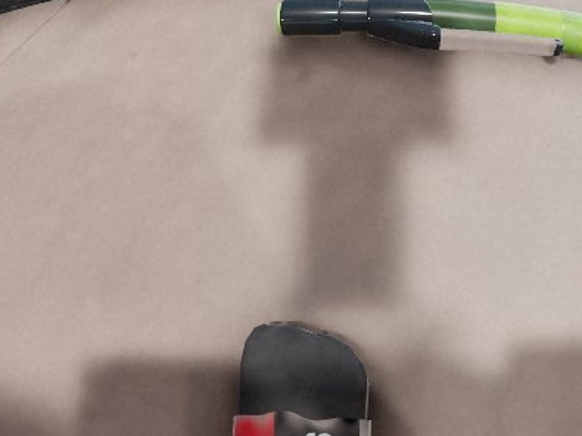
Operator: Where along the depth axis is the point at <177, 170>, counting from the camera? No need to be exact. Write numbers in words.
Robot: Eleven centimetres
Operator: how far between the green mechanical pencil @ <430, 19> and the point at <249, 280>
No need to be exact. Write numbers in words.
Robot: Seven centimetres
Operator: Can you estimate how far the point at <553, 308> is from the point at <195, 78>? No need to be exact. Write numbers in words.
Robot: Ten centimetres
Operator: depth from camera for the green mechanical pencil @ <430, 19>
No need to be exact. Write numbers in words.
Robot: Eleven centimetres
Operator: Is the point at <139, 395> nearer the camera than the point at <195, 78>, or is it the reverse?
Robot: The point at <139, 395>
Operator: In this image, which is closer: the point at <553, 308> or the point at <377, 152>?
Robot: The point at <553, 308>
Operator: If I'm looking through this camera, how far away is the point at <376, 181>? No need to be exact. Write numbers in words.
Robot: Ten centimetres
